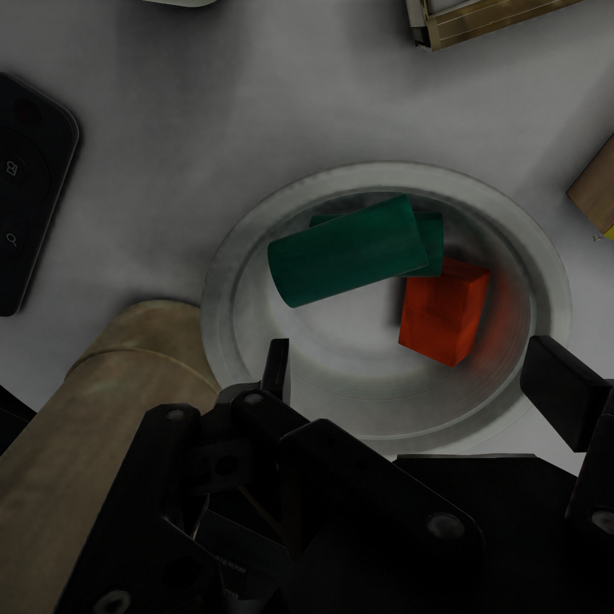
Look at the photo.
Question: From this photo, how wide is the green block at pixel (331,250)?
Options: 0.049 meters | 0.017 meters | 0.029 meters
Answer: 0.029 meters

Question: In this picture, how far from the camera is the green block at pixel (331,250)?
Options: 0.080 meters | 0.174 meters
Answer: 0.174 meters

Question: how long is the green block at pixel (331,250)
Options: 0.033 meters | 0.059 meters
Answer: 0.059 meters

